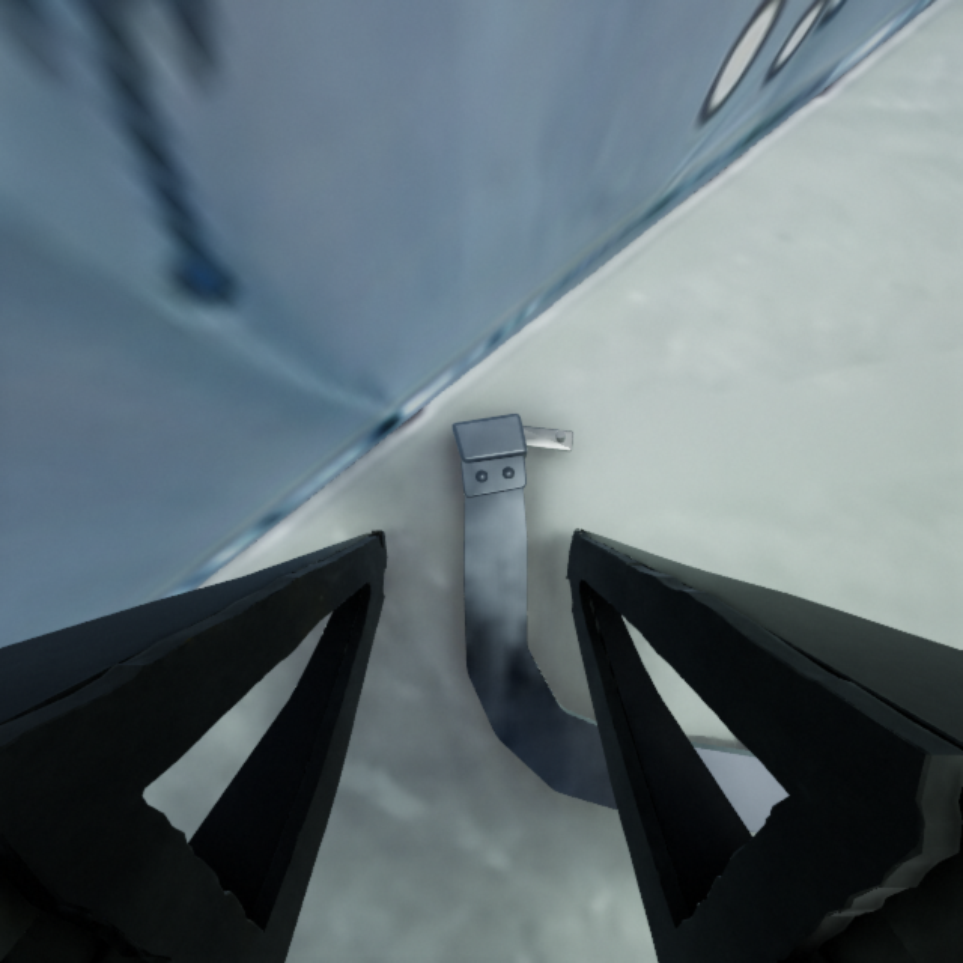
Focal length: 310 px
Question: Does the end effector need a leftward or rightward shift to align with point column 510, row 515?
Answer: right

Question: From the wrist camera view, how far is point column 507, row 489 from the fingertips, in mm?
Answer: 21

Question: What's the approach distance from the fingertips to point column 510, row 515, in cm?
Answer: 1.2

